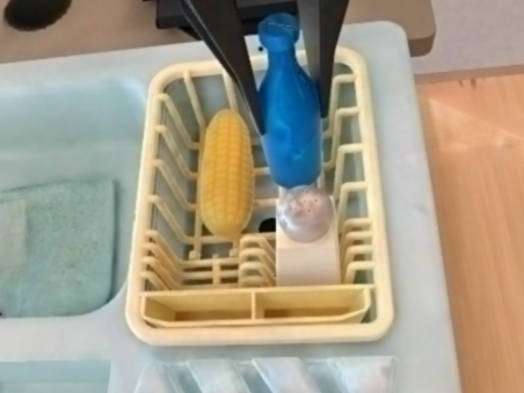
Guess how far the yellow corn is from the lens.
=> approx. 320 millimetres
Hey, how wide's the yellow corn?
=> approx. 33 millimetres
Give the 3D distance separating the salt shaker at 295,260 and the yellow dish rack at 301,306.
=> approx. 43 millimetres
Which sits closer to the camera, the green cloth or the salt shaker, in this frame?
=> the salt shaker
